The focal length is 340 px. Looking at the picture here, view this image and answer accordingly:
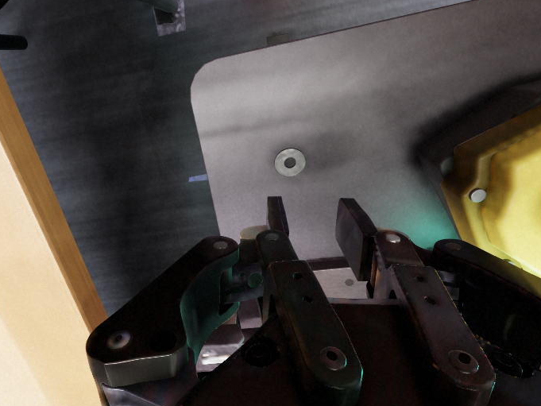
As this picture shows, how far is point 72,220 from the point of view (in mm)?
1174

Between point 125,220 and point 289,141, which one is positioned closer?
point 289,141

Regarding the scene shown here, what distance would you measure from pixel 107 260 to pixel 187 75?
744 mm

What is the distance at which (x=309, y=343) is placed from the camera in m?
0.075

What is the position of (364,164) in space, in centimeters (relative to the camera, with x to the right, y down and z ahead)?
(5.8, -2.5, 22.3)

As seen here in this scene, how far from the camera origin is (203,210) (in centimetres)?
116.7

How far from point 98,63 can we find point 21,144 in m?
0.908

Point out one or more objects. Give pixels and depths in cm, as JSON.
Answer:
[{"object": "washer", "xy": [289, 152], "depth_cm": 21.7}]

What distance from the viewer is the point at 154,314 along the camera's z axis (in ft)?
0.281

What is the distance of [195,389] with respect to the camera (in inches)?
2.78

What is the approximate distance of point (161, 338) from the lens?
7.8cm

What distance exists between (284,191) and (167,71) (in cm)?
89.8

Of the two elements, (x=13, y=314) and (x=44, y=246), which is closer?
(x=44, y=246)

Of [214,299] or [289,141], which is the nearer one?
[214,299]

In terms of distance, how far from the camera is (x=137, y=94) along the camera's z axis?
39.42 inches

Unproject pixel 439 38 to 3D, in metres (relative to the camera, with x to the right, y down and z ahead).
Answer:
(0.091, -0.091, 0.194)

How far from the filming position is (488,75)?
20.3cm

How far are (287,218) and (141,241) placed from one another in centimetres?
110.0
